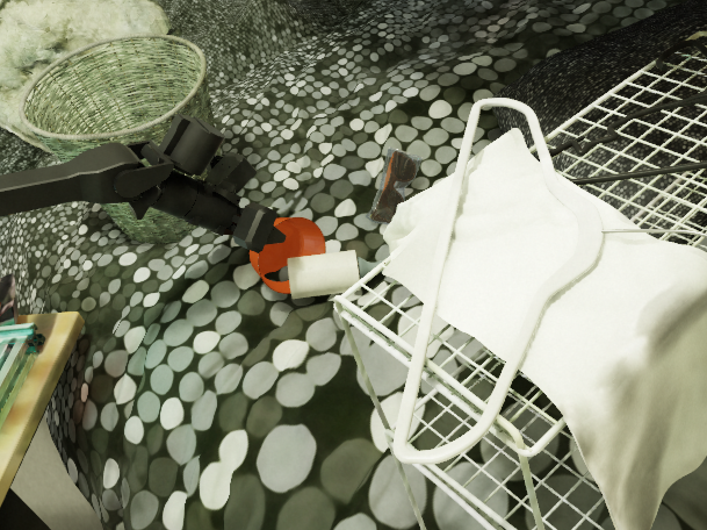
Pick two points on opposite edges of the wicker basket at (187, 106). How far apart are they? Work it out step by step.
Real span ≈ 29.0 cm
Opposite edges: (18, 112), (207, 77)
Apparent span = √((207 - 18)² + (112 - 77)²) = 192 px
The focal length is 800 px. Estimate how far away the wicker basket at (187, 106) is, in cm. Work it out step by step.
Depth = focal length × real span / apparent span = 800 × 29.0 / 192 = 120.8 cm
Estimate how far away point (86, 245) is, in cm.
138.6
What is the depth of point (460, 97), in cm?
149.9
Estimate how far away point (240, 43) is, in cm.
171.7
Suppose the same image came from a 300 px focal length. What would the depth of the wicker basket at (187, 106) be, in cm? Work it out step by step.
Depth = focal length × real span / apparent span = 300 × 29.0 / 192 = 45.3 cm
